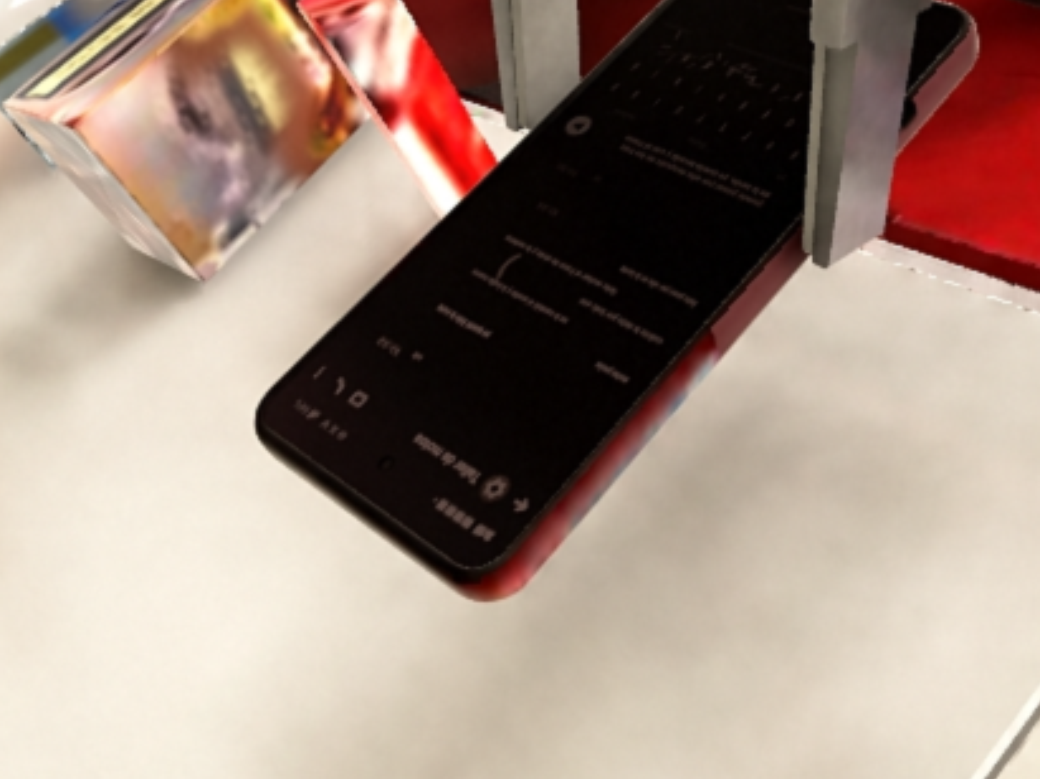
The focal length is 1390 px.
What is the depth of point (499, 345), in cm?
28.5
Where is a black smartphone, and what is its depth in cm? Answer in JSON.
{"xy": [618, 236], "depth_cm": 29.6}
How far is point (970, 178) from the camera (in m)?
1.720
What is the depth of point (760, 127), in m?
0.305
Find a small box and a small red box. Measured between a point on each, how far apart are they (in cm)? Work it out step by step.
Small box: pixel (145, 140), depth: about 49.9 cm
Small red box: pixel (337, 16), depth: about 42.3 cm
Offset in the image plane: about 9.2 cm
Depth offset = 49.9 - 42.3 = 7.6 cm
Straight-line distance = sqrt(offset in the image plane^2 + depth offset^2) = sqrt(9.2^2 + 7.6^2) = 11.9 cm
